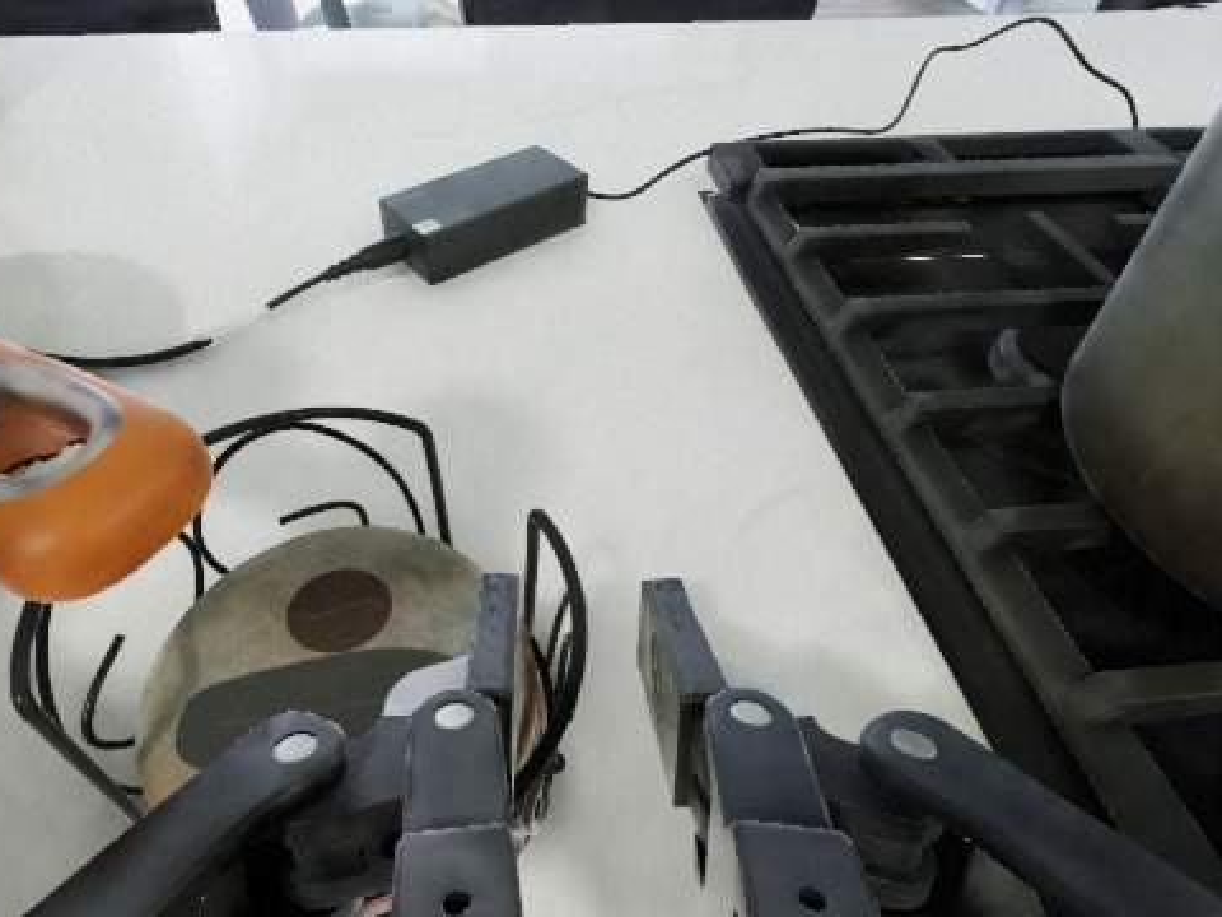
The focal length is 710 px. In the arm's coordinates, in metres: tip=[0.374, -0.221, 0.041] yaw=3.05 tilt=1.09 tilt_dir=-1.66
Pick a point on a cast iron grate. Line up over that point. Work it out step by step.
Cast iron grate: at (1136, 783)
Going straight down, the gripper lands at: (578, 636)
Offset right in the image ≈ 0.148 m
Offset up in the image ≈ -0.008 m
Image right, in the arm's axes = (cos(yaw), sin(yaw)) = (cos(3.05), sin(3.05)) = (-0.996, 0.091)
Image up, in the arm's axes = (-sin(yaw), cos(yaw)) = (-0.091, -0.996)
Move = offset right × image right + offset up × image up = 0.148 × (-0.996, 0.091) + (-0.008) × (-0.091, -0.996) = (-0.147, 0.021) m
Goal = tip + move = (0.374, -0.221) + (-0.147, 0.021) = (0.227, -0.200) m
Length of the move = √((-0.147)² + 0.021²) = 0.148 m
Lined up to begin with (within 0.02 m)? 0.148 ≥ 0.02, so no
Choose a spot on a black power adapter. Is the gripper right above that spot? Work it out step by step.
Black power adapter: at (497, 202)
Going straight down, the gripper lands at: (578, 636)
Offset right in the image ≈ -0.029 m
Offset up in the image ≈ 0.280 m
Image right, in the arm's axes = (cos(yaw), sin(yaw)) = (cos(3.05), sin(3.05)) = (-0.996, 0.091)
Image up, in the arm's axes = (-sin(yaw), cos(yaw)) = (-0.091, -0.996)
Move = offset right × image right + offset up × image up = -0.029 × (-0.996, 0.091) + 0.280 × (-0.091, -0.996) = (0.003, -0.282) m
Goal = tip + move = (0.374, -0.221) + (0.003, -0.282) = (0.377, -0.503) m
Length of the move = √(0.003² + (-0.282)²) = 0.282 m
Lined up (within 0.02 m)? 0.282 ≥ 0.02, so no
